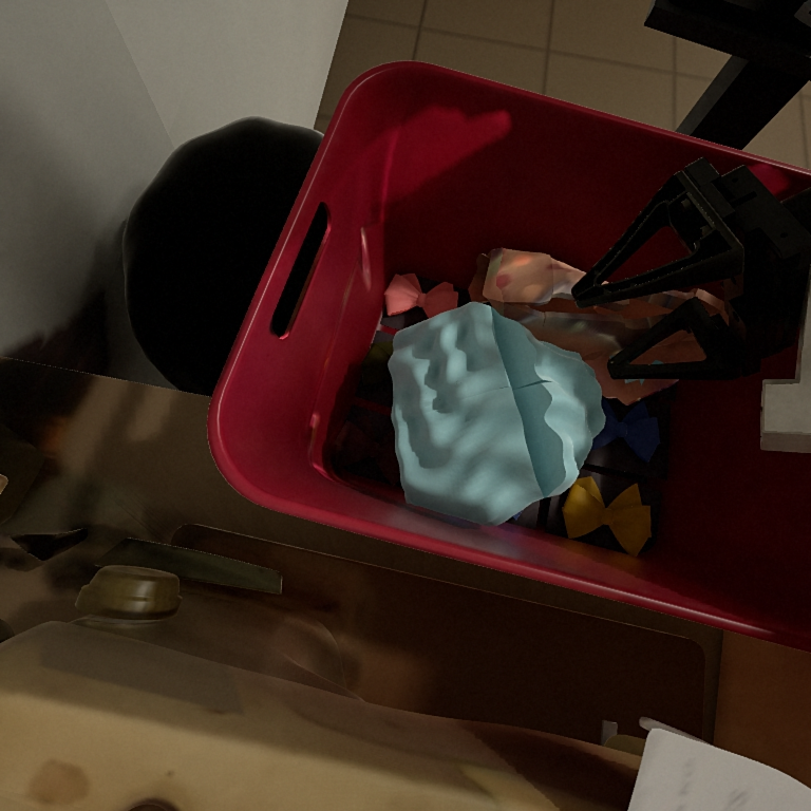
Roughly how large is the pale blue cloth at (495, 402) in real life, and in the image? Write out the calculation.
True size ≈ 14.3 cm
Endpoints: (484, 304), (510, 517)
Apparent size = √((510 − 484)² + (517 − 304)²) = 215 px
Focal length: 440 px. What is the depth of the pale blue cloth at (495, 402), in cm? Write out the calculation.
Depth = focal length × true size / apparent size = 440 × 14.3 / 215 = 29.3 cm
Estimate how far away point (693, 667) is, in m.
0.357
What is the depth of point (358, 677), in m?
0.343
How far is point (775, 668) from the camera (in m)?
0.324
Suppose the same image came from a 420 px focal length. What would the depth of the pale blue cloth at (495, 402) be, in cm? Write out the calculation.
Depth = focal length × true size / apparent size = 420 × 14.3 / 215 = 27.9 cm
